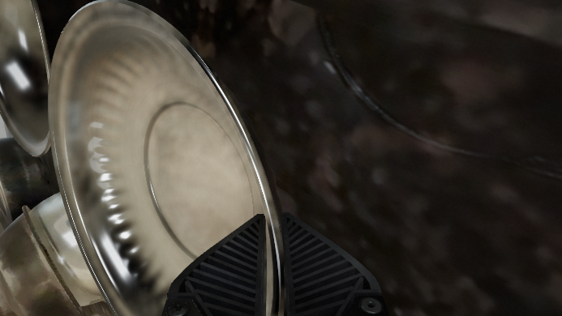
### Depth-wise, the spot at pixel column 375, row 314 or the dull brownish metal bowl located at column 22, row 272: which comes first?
The spot at pixel column 375, row 314.

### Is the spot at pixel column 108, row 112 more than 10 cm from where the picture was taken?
Yes.

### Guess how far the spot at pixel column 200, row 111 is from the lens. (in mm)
Around 168 mm.

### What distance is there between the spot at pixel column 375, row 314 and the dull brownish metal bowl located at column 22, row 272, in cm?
Around 40 cm.

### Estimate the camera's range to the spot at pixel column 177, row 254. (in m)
Around 0.21 m.

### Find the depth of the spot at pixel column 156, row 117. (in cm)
Around 19 cm.

